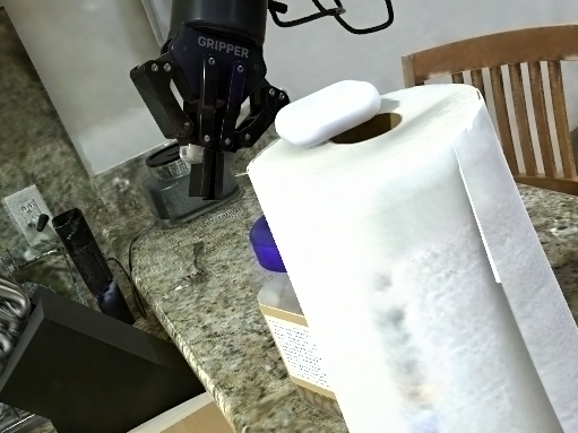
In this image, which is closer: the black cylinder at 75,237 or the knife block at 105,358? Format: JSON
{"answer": "knife block"}
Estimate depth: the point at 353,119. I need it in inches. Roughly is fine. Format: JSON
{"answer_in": 15}
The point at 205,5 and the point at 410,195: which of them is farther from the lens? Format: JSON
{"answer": "point at 205,5"}
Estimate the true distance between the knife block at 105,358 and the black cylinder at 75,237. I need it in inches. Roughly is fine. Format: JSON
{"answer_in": 14}
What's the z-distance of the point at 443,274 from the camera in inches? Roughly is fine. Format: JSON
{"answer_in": 13}
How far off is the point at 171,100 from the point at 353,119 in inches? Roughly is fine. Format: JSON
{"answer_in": 7}
